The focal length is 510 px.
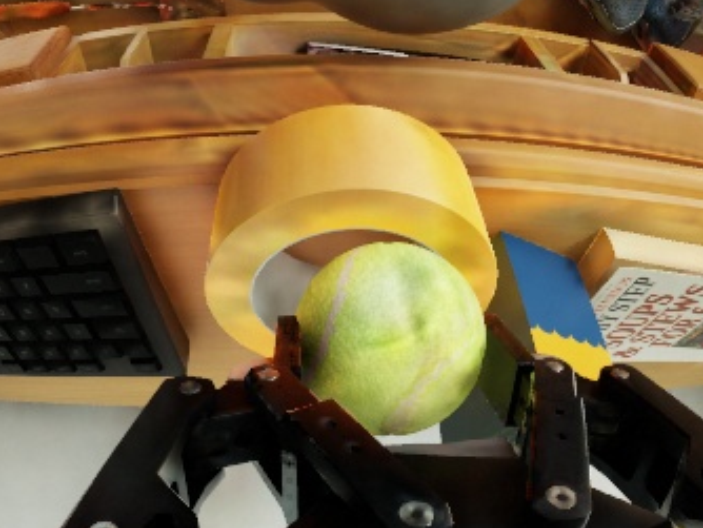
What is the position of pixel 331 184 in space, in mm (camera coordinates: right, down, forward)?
(-6, -24, 154)

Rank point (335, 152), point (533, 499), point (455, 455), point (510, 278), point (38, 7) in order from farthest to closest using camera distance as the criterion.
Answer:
point (38, 7) > point (510, 278) > point (335, 152) > point (455, 455) > point (533, 499)

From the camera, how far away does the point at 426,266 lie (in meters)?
0.148

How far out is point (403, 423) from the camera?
143 millimetres

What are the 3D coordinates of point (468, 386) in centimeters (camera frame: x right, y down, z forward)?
(3.6, 3.6, 14.8)

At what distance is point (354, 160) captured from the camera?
0.527 feet

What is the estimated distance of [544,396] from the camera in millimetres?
104

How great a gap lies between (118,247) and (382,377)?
13.9 centimetres

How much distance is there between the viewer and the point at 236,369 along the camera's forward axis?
13.0cm

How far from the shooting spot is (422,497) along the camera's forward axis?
74mm

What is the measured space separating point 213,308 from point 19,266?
106 mm

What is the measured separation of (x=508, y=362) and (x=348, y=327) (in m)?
0.047

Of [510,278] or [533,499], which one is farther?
[510,278]

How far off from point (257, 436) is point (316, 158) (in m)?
0.090

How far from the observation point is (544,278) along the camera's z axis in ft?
0.759

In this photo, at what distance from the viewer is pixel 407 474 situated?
0.259 feet

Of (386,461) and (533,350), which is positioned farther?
(533,350)
